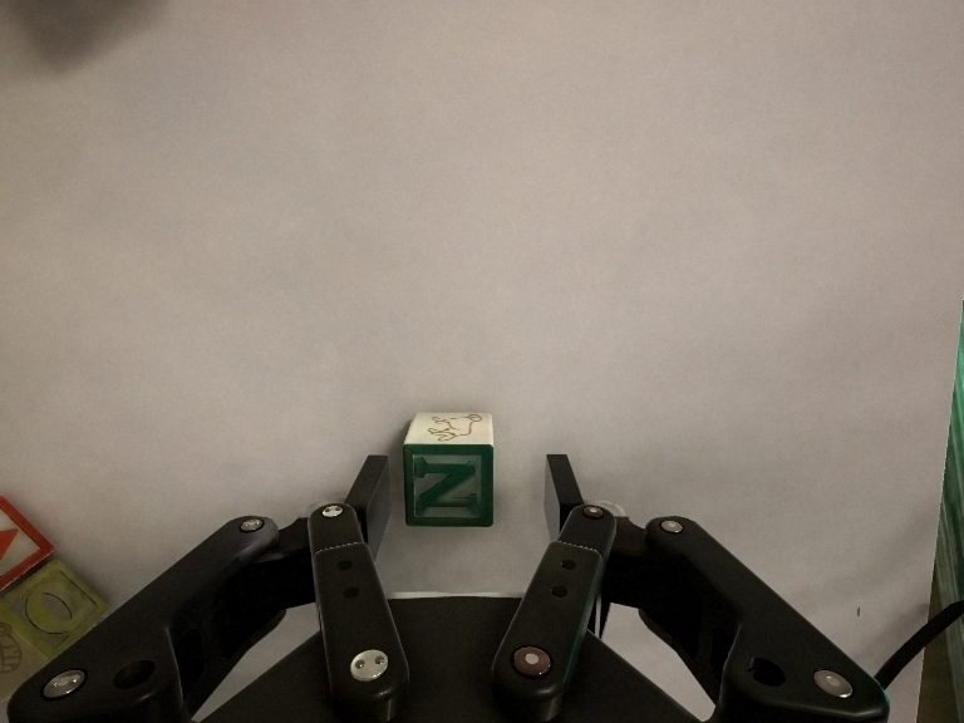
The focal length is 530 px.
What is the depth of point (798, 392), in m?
0.196
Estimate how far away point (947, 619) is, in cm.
20.6
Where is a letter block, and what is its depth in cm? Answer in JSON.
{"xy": [461, 478], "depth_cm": 17.1}
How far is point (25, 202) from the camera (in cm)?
18.2
